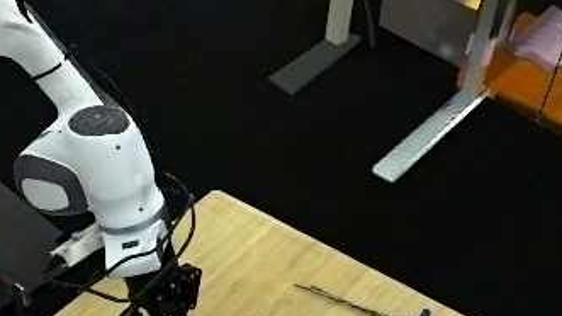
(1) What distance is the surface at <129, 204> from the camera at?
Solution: 43.4 inches.
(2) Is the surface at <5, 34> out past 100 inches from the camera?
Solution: Nope.
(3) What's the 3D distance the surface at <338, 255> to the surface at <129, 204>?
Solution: 27.2 inches.
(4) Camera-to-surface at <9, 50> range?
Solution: 44.8 inches.
